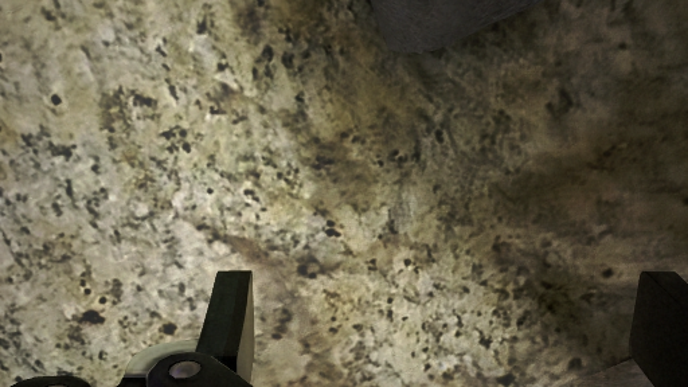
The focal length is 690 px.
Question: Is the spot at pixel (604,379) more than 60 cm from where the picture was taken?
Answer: Nope.

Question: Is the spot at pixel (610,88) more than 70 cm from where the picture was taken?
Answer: Nope.

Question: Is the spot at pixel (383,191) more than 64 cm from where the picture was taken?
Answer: Nope.

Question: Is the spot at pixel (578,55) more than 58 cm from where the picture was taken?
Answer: Nope.

